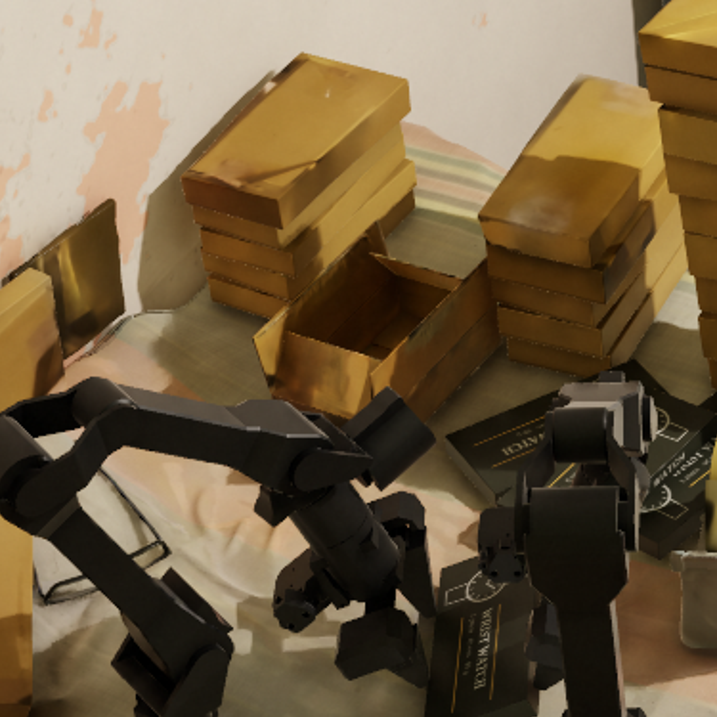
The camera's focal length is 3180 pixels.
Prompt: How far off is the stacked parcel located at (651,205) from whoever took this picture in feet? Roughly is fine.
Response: 9 feet

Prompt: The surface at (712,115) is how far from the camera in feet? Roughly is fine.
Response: 9 feet

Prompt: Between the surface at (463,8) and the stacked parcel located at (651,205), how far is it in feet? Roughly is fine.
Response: 2 feet

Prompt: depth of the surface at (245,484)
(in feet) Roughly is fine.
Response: 9 feet

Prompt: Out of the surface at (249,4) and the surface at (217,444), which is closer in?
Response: the surface at (217,444)

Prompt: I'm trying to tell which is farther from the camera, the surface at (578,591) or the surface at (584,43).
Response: the surface at (584,43)

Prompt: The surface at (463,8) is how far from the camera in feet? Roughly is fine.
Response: 11 feet

